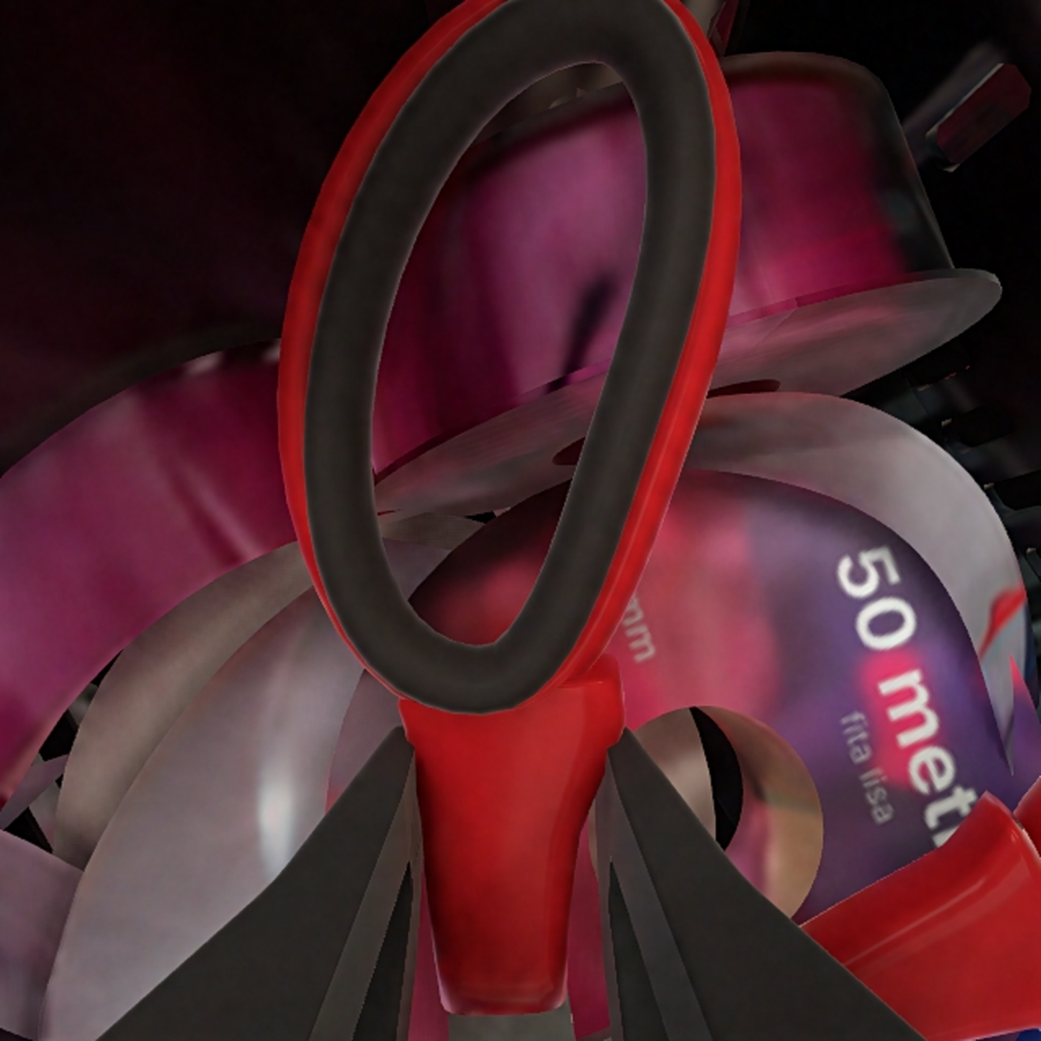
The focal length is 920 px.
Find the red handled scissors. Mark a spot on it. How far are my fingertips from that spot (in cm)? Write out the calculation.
Where the fingertips would meet: at (510, 765), depth ~ 10.8 cm
Red handled scissors: at (506, 713), depth ~ 9.6 cm
Forward = object depth - fingertip depth = 9.6 - 10.8 = -1.2 cm
Right of the fingertips ~ 0.0 cm
Down from the fingertips ~ -0.9 cm
Distance = sqrt(forward**2 + right**2 + down**2) = sqrt((-1.2)**2 + 0.0**2 + (-0.9)**2) = 1.5 cm
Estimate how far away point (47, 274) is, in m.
0.103
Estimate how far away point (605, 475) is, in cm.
9.0
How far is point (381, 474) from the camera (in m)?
0.123
